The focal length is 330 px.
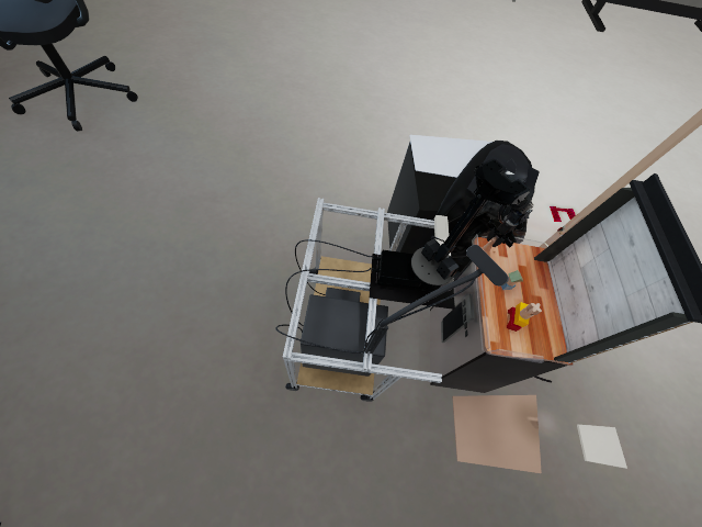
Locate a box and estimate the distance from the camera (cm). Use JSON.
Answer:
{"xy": [429, 164], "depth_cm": 133.6}

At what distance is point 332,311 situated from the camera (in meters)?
1.00

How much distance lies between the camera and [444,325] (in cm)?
128.5

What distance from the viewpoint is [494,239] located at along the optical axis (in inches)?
39.77

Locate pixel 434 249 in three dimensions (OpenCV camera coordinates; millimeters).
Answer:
(223, -36, 867)

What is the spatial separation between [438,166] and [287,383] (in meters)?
1.06

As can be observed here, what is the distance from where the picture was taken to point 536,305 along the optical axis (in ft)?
2.87

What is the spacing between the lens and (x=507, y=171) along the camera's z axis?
4.226ft

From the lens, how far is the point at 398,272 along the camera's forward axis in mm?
915

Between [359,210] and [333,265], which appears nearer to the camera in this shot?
[359,210]

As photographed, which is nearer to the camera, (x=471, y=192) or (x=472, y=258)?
(x=472, y=258)

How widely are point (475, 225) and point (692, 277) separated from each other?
0.66 meters

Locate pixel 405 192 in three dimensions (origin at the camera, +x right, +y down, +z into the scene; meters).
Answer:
(0.239, -0.311, 1.438)

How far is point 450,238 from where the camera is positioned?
80.3 centimetres

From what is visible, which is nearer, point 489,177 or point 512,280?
point 489,177

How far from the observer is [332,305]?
1.00 meters

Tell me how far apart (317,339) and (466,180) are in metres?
0.84

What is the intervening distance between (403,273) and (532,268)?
479 millimetres
